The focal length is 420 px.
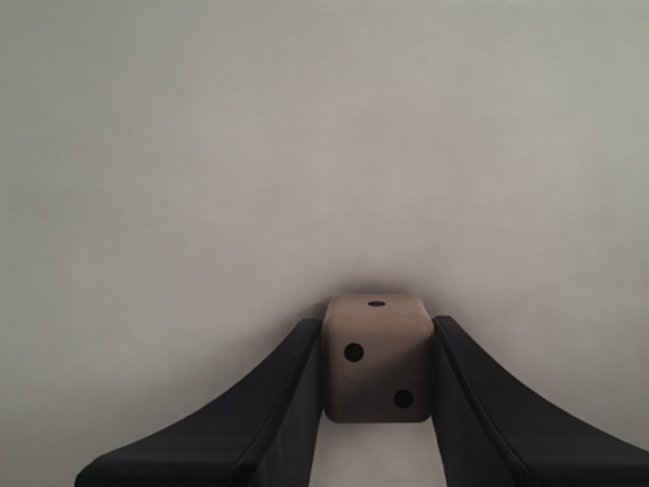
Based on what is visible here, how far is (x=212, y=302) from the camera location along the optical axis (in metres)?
0.143

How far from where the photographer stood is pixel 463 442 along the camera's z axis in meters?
0.078

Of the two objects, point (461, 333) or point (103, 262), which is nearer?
point (461, 333)

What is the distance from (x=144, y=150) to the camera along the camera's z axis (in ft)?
0.454

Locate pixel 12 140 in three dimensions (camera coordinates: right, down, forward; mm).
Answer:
(-96, -32, 142)

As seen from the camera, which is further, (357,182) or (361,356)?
(357,182)

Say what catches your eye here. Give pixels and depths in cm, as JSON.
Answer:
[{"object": "die", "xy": [394, 378], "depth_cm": 10.8}]

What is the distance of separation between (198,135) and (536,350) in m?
0.129

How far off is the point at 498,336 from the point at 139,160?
129 millimetres

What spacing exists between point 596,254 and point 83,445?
0.184 m

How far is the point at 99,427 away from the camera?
0.500 ft

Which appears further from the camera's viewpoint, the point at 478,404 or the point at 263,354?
the point at 263,354

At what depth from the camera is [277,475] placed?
2.65 inches

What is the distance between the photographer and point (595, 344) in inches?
5.20

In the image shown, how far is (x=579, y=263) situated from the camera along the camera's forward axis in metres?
0.129

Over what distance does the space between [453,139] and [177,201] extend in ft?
0.293

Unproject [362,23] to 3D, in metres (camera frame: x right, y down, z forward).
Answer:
(0.012, -0.066, 0.127)

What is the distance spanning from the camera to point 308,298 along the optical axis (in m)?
0.139
